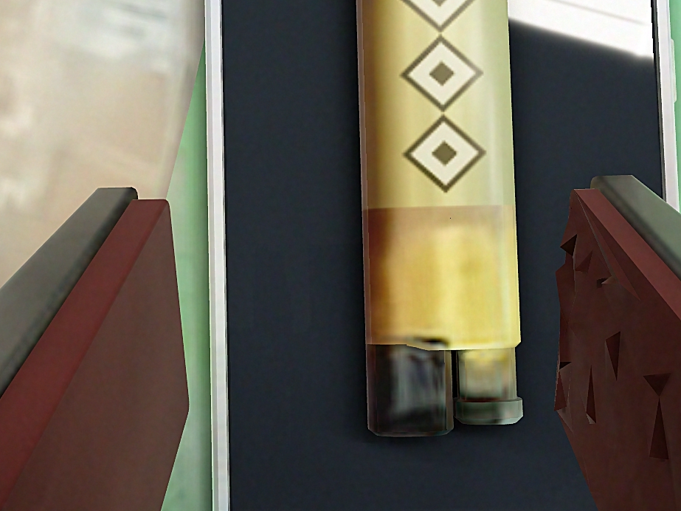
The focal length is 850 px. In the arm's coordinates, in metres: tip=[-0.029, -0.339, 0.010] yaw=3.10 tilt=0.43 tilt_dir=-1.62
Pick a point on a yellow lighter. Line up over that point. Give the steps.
Yellow lighter: at (433, 73)
Spot straight below the gripper: (354, 292)
Gap right in the picture ≈ 0.014 m
Gap up in the picture ≈ 0.034 m
Picture right, in the arm's axes = (cos(yaw), sin(yaw)) = (cos(3.10), sin(3.10)) = (-0.999, 0.042)
Picture up, in the arm's axes = (-sin(yaw), cos(yaw)) = (-0.042, -0.999)
Move = gap right × picture right + gap up × picture up = 0.014 × (-0.999, 0.042) + 0.034 × (-0.042, -0.999) = (-0.015, -0.033) m
Target = tip + move = (-0.029, -0.339) + (-0.015, -0.033) = (-0.044, -0.372) m
Length of the move = √((-0.015)² + (-0.033)²) = 0.036 m
Lined up before moving (within 0.02 m)? 0.036 ≥ 0.02, so no
